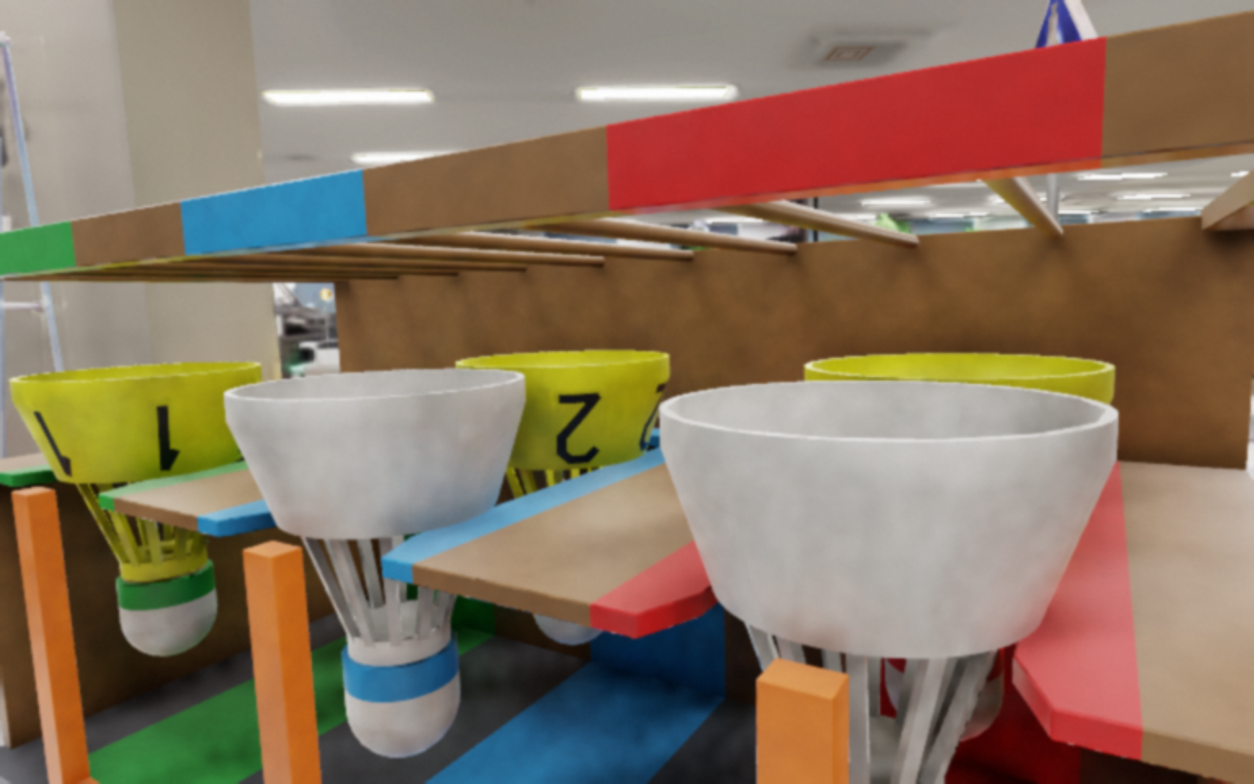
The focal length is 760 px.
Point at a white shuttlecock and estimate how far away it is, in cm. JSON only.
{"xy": [346, 446], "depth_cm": 14.8}
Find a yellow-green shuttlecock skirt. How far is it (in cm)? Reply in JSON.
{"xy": [116, 446], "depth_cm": 21.3}
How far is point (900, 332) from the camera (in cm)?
23.2
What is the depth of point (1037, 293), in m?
0.21
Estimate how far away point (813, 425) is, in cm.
15.1
